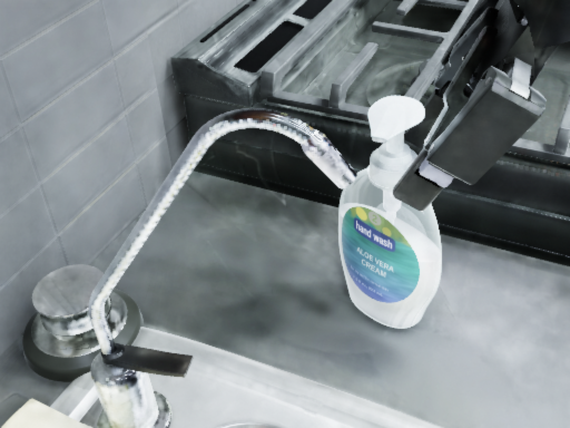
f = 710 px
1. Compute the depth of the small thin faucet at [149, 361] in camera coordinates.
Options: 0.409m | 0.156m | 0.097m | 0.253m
0.409m
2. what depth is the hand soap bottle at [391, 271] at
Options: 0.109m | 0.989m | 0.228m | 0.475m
0.475m
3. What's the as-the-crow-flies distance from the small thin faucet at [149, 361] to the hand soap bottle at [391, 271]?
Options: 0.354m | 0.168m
0.168m
